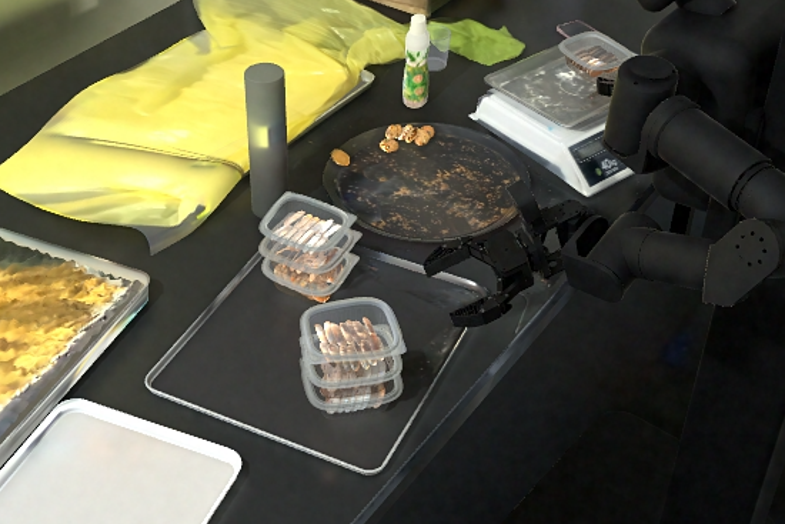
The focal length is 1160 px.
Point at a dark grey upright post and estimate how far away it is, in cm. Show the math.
Location: (266, 190)
Opposite edges: (248, 141), (286, 139)
Apparent span = sqrt((286 - 248)^2 + (141 - 139)^2) = 38 px
True span ≈ 6.9 cm
Distance = focal length * true span / apparent span = 1160 * 6.9 / 38 = 210.6 cm
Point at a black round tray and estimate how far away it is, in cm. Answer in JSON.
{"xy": [424, 206], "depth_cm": 223.1}
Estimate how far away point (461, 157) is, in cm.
236.7
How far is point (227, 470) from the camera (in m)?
1.70
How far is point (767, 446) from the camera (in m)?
2.02
